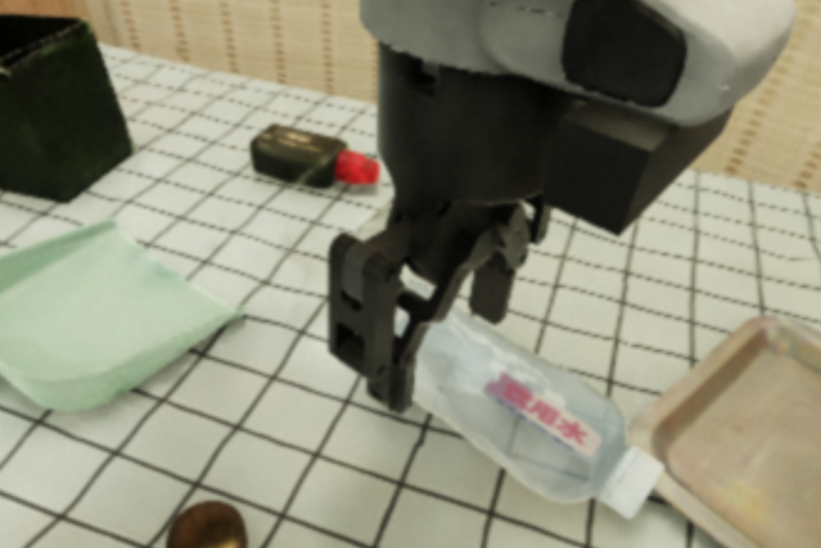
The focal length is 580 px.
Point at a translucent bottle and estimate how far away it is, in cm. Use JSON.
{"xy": [561, 422], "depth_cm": 26.2}
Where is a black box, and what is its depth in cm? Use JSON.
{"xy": [18, 117], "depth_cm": 39.1}
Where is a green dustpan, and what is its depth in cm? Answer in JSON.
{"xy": [65, 303], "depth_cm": 36.3}
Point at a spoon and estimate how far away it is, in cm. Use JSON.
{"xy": [202, 529], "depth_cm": 26.3}
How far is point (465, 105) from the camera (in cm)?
17.9
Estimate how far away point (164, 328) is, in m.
0.354
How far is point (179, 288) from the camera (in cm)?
38.0
